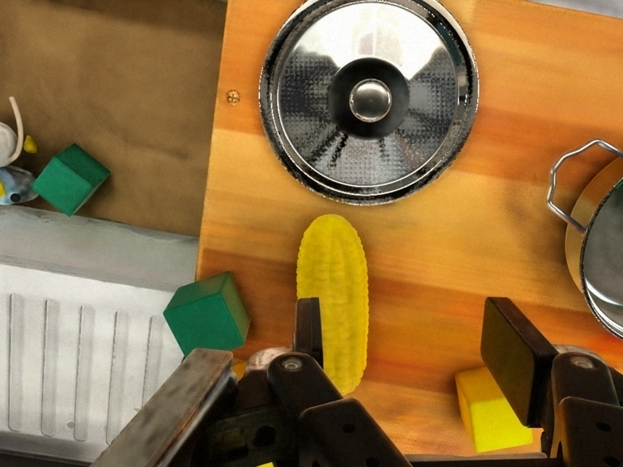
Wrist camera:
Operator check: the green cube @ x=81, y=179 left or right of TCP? left
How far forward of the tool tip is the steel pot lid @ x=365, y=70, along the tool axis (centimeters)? 9
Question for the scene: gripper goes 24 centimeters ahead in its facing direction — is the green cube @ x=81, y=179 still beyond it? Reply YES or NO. NO
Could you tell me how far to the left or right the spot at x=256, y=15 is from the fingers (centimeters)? left by 5
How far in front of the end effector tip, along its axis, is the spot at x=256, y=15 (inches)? 4
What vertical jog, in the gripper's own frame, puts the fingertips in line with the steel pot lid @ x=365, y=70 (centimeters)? up by 8
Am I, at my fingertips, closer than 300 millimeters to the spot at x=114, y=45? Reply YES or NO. YES
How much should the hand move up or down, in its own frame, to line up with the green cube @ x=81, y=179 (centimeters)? up by 1
